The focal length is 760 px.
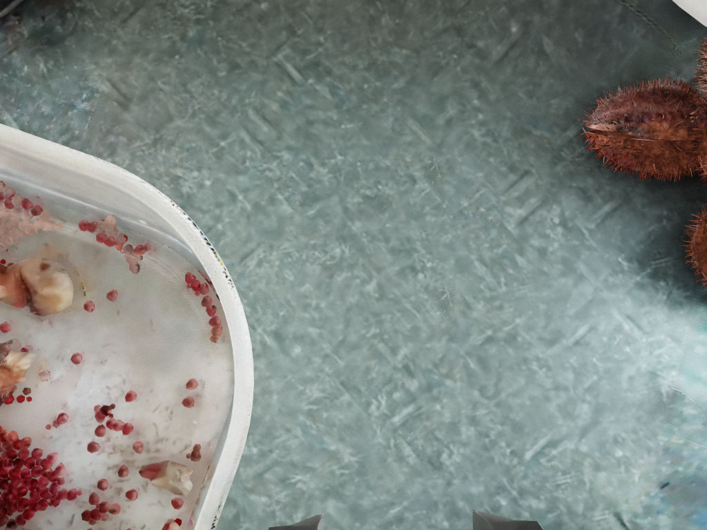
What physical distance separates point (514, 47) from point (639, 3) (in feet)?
0.190

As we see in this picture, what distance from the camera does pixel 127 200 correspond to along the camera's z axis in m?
0.274

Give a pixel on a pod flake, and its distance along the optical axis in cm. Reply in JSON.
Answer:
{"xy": [13, 367], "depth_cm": 30.8}

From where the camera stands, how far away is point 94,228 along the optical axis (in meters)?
0.318

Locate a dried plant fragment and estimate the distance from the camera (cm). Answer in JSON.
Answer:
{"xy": [30, 292], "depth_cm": 31.4}

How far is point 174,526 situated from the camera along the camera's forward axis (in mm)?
304

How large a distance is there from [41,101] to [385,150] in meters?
0.152

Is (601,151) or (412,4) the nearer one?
(601,151)

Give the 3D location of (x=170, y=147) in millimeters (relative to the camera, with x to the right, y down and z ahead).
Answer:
(-79, -51, 328)

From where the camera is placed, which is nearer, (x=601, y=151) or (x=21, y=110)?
(x=601, y=151)

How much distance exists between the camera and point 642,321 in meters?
0.320

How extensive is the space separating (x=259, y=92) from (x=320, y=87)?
0.027 meters

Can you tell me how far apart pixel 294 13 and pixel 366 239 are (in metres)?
0.105

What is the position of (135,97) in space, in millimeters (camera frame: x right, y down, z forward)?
(-95, -73, 330)

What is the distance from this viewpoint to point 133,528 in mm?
312

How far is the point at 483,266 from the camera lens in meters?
0.322

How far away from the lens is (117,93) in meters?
0.330

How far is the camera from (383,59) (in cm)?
33.0
